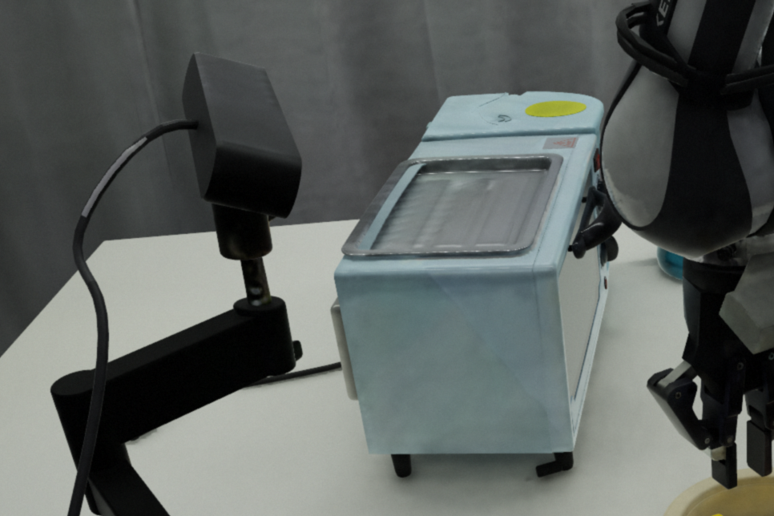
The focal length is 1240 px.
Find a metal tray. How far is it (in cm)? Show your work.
Pixel: (507, 191)
Edges: (368, 207), (547, 202)
Size in the image = sqrt((547 - 368)**2 + (207 - 202)**2) = 179 px
Real size ~ 16.0 cm
Depth = focal length * real size / size in the image = 1240 * 16.0 / 179 = 110.8 cm
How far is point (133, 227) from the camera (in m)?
1.86
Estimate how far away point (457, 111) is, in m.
1.31
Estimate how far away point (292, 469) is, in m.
1.13
